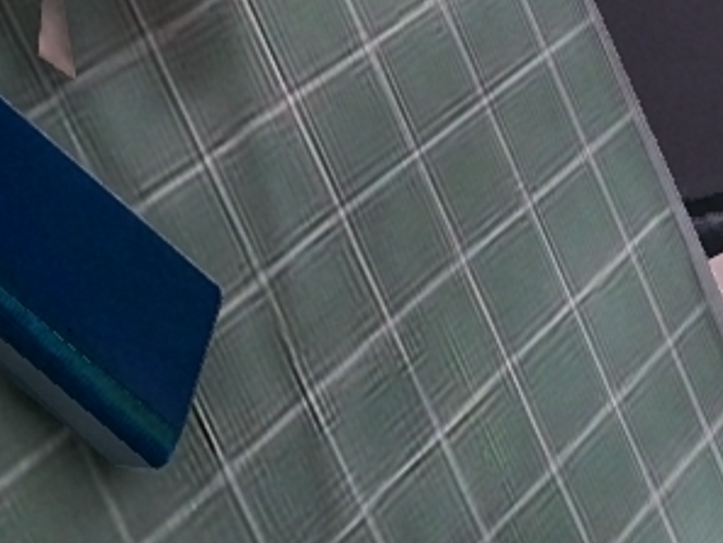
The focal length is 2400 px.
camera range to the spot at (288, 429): 0.709 meters
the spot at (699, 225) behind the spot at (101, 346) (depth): 0.535 meters
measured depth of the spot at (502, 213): 0.815 meters
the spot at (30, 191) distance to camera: 0.603 meters
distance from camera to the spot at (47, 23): 0.639 meters
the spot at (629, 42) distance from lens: 1.105 meters
